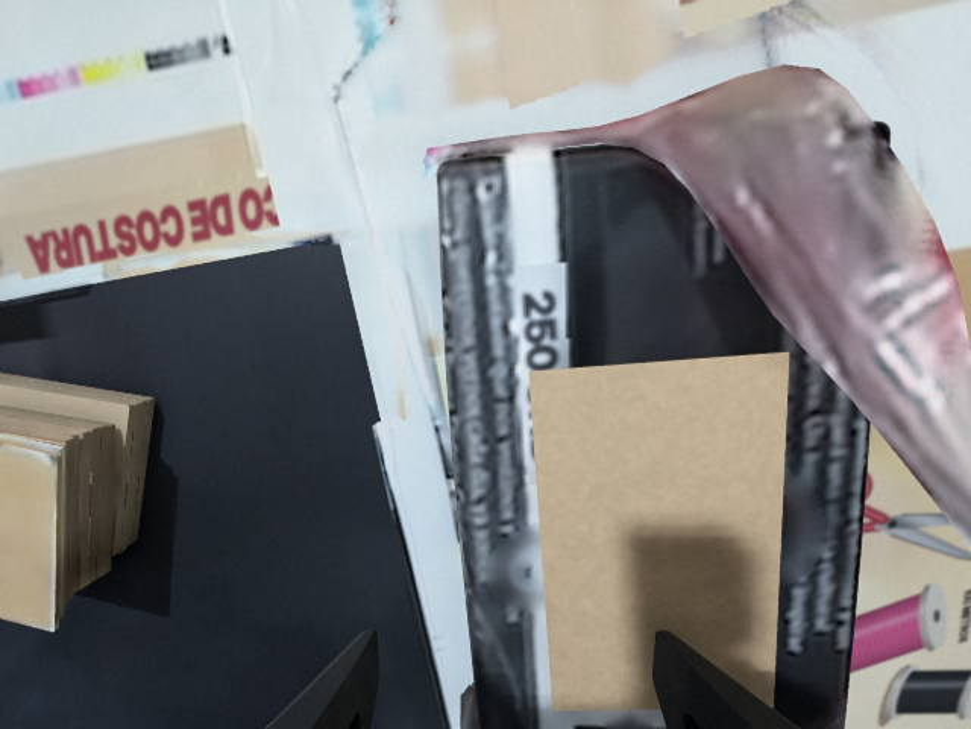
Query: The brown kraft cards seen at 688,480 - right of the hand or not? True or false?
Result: True.
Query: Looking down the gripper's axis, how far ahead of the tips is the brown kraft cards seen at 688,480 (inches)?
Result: 0.6 inches.
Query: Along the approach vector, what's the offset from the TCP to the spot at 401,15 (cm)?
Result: 8.3 centimetres.
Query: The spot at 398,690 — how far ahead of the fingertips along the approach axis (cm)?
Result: 8.0 centimetres.
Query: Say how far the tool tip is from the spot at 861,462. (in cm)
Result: 10.0 centimetres.
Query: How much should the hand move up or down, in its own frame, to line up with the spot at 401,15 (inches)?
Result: 7.1 inches up.
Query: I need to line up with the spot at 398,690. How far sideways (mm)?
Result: 49 millimetres left.
